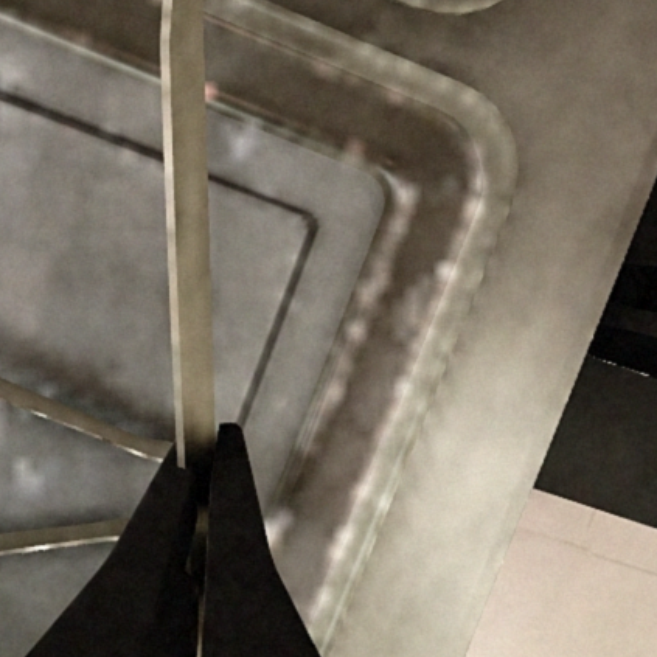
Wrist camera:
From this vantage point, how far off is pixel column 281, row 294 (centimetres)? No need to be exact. 26 centimeters
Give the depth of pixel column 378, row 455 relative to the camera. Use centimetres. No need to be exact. 23 centimeters
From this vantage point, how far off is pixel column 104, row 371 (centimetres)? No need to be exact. 25 centimeters
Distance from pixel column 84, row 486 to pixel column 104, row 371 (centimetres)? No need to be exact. 4 centimeters
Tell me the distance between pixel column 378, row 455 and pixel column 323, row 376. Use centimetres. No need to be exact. 4 centimeters
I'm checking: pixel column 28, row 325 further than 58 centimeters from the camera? no
